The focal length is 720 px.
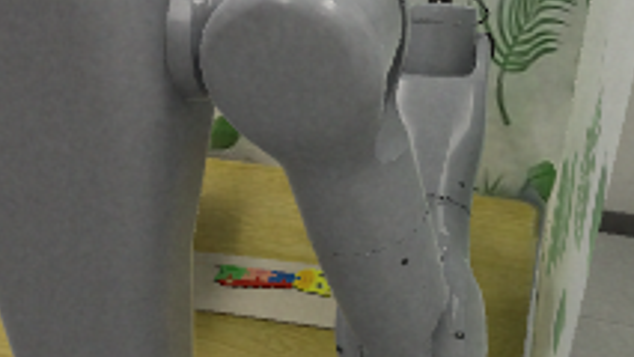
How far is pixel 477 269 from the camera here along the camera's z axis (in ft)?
3.60

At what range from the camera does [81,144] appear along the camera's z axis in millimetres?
464

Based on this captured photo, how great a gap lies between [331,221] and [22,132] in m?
0.22

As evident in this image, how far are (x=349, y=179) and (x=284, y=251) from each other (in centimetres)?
66.9

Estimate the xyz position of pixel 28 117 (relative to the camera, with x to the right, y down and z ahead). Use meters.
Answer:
(-0.196, -0.041, 0.466)

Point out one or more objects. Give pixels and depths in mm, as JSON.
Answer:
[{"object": "giraffe puzzle board", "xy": [257, 304], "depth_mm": 1001}]

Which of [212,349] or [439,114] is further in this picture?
[212,349]

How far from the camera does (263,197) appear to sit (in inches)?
50.09

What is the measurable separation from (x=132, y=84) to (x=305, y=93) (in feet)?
0.37

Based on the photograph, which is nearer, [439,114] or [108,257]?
[108,257]

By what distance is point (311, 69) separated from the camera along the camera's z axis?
0.41 meters

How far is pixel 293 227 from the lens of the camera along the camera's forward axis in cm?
118.8

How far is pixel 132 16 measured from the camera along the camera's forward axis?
42.4 centimetres

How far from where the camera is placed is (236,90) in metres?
0.43

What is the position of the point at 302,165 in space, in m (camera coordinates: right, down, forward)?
(-0.011, -0.009, 0.469)

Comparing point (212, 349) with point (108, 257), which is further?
point (212, 349)

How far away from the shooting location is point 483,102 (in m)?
0.71

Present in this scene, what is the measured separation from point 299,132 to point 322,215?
0.08 m
